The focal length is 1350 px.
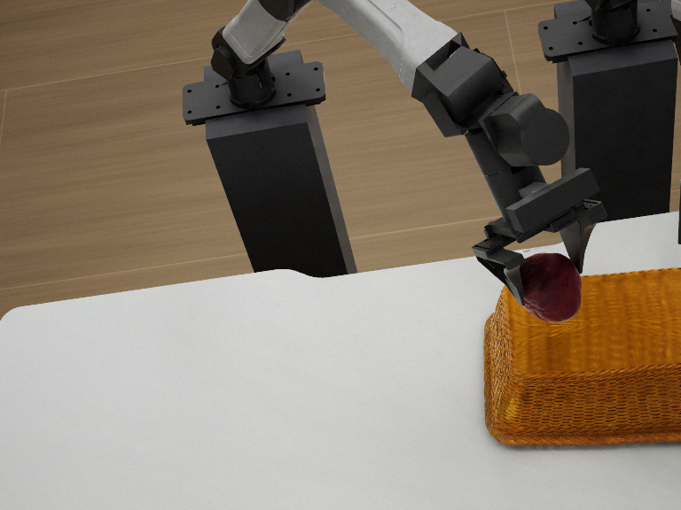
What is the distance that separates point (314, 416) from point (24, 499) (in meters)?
0.371

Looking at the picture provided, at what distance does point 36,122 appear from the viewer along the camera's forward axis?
316.0 cm

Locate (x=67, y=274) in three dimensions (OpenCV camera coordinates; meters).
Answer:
(-0.580, 0.042, 2.873)

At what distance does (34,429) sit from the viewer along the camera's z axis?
1.719 meters

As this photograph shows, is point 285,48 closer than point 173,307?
No

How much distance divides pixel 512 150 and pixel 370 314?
45.5 cm

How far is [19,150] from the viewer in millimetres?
3114

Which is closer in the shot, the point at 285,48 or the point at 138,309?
the point at 138,309

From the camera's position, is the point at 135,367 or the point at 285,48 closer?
the point at 135,367

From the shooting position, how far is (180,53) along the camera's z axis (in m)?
3.221

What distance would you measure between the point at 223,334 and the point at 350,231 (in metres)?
1.086

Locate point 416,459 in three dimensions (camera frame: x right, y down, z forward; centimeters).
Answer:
(9.0, 24.4, 160.8)

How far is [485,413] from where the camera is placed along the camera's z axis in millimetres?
1615

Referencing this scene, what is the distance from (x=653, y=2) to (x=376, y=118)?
1206 mm

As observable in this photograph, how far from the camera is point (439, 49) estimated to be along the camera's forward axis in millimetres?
1387

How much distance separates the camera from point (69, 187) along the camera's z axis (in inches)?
118.99

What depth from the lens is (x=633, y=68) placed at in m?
1.795
